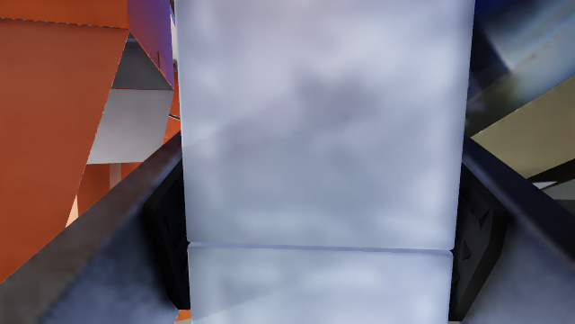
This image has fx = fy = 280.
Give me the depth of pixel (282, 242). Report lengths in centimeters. 4.5 cm
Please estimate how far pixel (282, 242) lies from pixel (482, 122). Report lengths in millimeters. 794 mm
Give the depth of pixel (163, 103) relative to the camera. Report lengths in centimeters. 40.2 cm
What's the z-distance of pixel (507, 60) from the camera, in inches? 25.0 in
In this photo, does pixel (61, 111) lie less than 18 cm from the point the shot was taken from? yes
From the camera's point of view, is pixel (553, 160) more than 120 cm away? no
